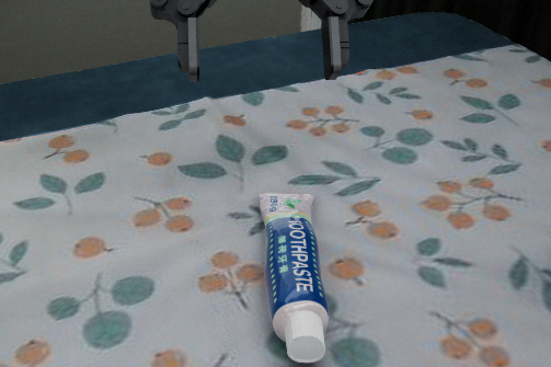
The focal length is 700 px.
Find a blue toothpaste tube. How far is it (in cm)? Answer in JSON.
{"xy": [293, 216], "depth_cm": 53.8}
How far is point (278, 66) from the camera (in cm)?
80.4
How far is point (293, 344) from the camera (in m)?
0.42
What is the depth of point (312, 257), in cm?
48.5
